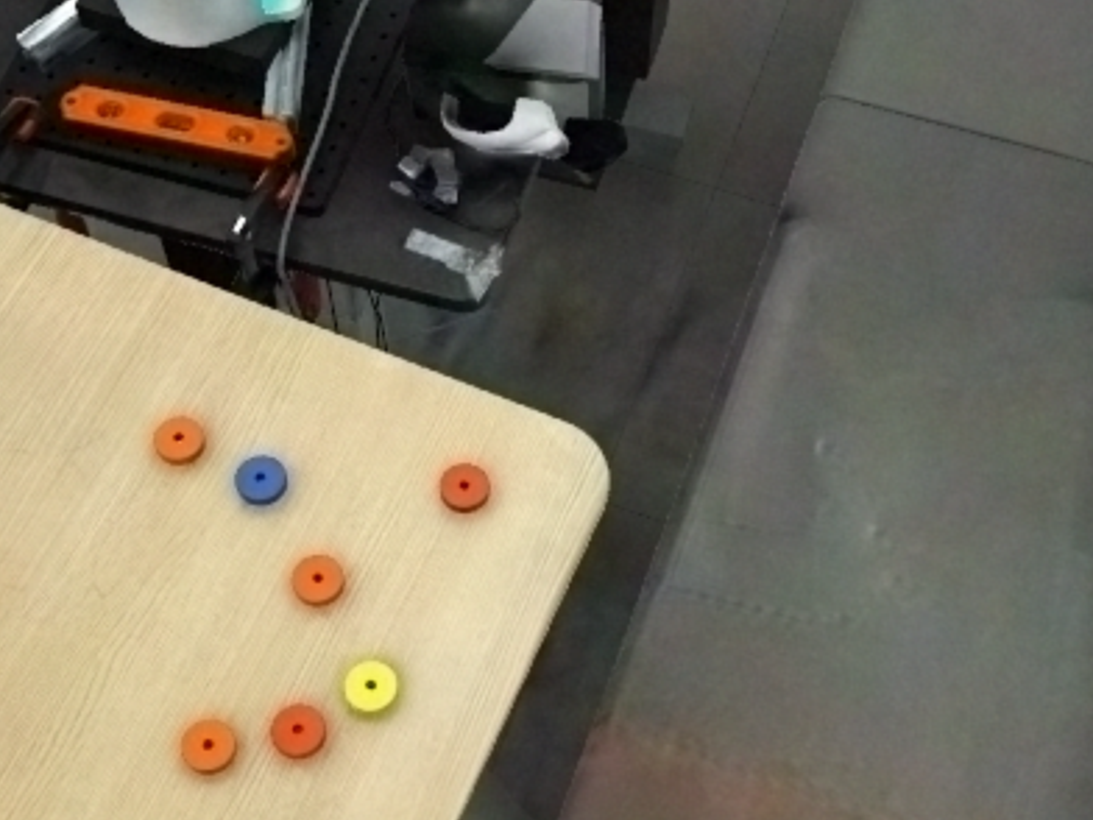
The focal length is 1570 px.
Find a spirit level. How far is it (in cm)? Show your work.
Pixel: (252, 140)
Opposite edges: (59, 104), (295, 150)
Apparent size = sqrt((295 - 59)^2 + (150 - 104)^2) = 240 px
Real size ≈ 20.2 cm
Distance from the camera = focal length * real size / apparent size = 1570 * 20.2 / 240 = 132.1 cm
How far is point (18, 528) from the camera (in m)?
1.125
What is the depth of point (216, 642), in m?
1.092
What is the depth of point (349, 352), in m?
1.199
